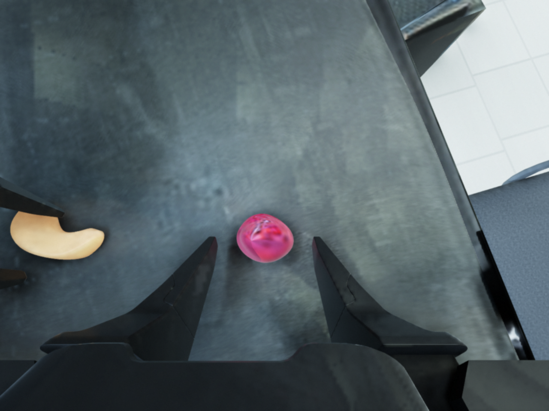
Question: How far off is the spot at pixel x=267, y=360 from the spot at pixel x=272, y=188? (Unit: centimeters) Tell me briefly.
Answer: Straight line: 12.6 cm.

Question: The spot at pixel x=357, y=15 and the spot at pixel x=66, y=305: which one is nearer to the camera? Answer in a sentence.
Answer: I'd say the spot at pixel x=66, y=305.

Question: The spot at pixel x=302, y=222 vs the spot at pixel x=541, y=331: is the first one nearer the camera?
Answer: Yep

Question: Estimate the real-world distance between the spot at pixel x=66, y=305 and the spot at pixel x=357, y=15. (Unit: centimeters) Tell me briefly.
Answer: Roughly 33.4 cm.

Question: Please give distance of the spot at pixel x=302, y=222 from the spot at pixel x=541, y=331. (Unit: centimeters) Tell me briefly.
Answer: Roughly 68.8 cm.

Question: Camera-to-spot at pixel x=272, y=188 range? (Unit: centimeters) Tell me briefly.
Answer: 15.7 cm or so.

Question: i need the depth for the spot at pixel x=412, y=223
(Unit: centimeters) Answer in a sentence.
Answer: The spot at pixel x=412, y=223 sits about 15.2 cm away.

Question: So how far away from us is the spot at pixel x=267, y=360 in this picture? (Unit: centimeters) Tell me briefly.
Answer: About 14.3 cm.

